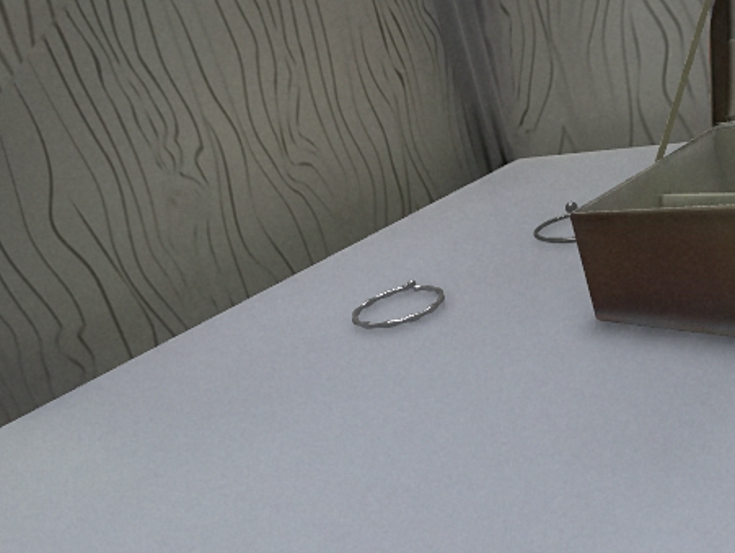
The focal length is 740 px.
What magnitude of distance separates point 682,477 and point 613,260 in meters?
0.140

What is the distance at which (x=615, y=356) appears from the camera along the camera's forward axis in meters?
0.357

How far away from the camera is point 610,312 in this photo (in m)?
0.388

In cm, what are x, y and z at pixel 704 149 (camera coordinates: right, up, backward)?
(22.3, 8.4, -47.5)

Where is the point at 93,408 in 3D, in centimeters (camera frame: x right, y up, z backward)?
(-18.2, -8.8, -51.6)

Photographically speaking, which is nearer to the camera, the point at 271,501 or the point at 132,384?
the point at 271,501

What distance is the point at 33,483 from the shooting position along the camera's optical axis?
1.413ft

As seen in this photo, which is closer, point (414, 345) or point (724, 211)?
point (724, 211)

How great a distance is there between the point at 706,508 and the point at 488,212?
0.469 m

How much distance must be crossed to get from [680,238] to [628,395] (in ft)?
0.260

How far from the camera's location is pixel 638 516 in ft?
0.818

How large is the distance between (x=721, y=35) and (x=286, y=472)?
398 millimetres

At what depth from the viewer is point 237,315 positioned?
62.1 cm

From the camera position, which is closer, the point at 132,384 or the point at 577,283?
the point at 577,283

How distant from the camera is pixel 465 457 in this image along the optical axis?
317mm

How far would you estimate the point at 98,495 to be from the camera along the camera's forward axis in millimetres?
392

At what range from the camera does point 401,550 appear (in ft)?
0.896
